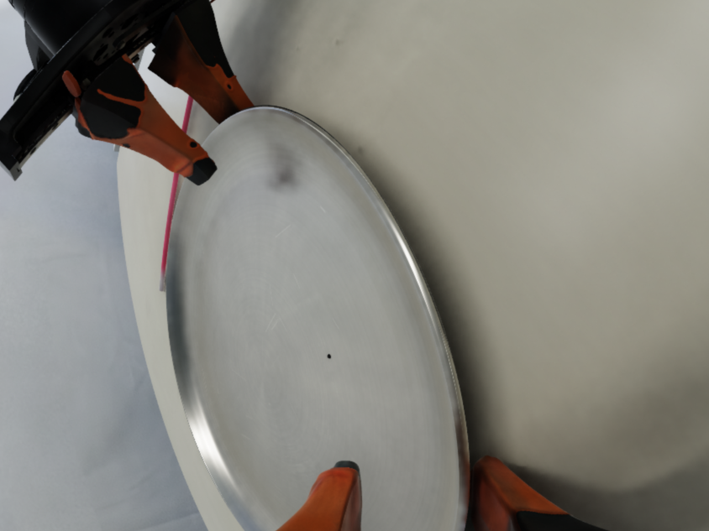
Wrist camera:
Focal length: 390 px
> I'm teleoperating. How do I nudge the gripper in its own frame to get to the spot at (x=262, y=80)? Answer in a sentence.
The arm brings its fingertips to the spot at (x=262, y=80) by translating the gripper 74 mm to the left, 152 mm up and 92 mm forward.
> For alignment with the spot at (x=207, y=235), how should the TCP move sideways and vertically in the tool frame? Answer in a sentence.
Depth aside, aligning with the spot at (x=207, y=235) needs a move of 125 mm to the left and 69 mm up.
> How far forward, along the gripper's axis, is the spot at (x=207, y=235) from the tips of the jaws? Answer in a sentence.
Along the gripper's pointing direction, the spot at (x=207, y=235) lies ahead of the fingertips by 135 mm.
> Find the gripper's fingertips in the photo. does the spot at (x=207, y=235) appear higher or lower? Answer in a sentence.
In the photo, the spot at (x=207, y=235) appears higher than the gripper's fingertips.
